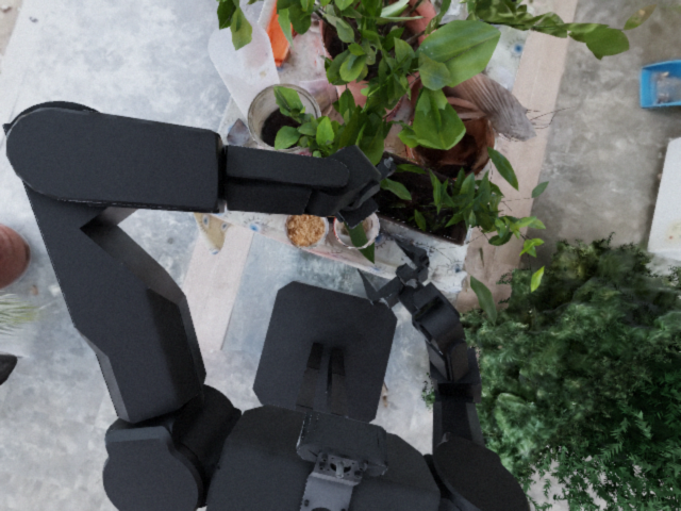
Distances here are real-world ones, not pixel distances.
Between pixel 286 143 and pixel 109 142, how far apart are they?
37.8cm

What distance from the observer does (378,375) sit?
1.337m

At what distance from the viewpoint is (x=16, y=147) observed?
0.235 metres

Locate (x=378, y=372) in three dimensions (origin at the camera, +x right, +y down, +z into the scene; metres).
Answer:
(0.183, 0.563, 1.338)

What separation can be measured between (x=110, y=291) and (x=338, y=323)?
3.692ft

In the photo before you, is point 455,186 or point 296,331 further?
point 296,331

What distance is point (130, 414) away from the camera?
312 mm

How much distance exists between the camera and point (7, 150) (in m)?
0.234

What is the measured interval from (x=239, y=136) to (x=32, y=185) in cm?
63.8

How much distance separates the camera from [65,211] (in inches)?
10.53

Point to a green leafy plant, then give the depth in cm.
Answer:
(442,51), 46.3 cm

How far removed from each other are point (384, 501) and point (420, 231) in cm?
53.4

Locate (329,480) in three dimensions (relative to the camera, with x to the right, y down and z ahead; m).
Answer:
(-0.013, 0.256, 0.315)

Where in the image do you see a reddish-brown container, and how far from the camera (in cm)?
[481, 129], 75.5 cm

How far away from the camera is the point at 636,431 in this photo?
3.215 ft

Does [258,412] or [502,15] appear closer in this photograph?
[258,412]

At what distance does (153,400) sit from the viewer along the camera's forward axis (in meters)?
0.317

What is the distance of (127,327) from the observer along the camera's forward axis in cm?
29.8

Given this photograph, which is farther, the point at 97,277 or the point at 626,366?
the point at 626,366
